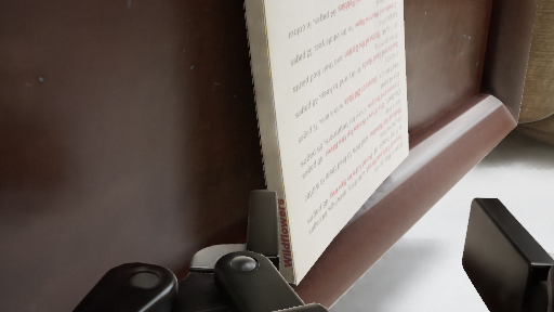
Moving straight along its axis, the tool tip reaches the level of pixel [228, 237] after 4.8 centimeters.
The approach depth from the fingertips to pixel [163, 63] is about 2.2 centimeters.
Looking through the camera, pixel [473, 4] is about 43.5 centimeters away.
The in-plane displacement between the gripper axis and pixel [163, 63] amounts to 5.8 centimeters left and 4.0 centimeters up.
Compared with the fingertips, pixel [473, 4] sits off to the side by 12.2 centimeters right.
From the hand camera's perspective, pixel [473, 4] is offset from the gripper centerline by 2.8 centimeters up.
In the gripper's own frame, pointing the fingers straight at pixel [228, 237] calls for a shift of 4.2 centimeters left and 2.9 centimeters down.
